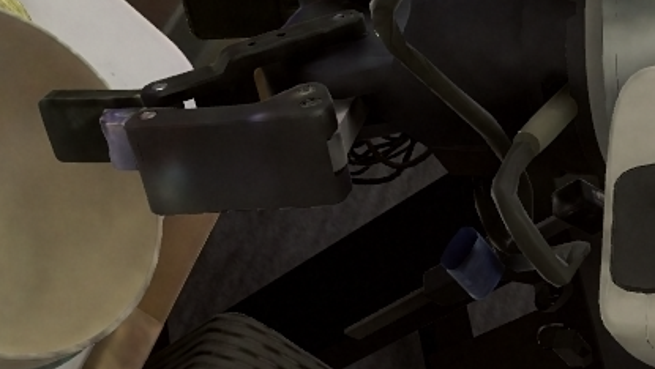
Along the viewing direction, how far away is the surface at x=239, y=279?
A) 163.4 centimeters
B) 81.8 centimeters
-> A
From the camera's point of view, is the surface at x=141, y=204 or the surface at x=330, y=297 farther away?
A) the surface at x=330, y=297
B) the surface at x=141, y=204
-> A
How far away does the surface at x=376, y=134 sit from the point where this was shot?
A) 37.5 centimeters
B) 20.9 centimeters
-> A
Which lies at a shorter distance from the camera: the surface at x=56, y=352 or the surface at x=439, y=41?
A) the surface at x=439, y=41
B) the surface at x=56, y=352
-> A
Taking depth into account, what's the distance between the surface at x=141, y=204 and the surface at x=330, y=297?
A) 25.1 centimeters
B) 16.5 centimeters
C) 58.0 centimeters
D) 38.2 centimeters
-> C
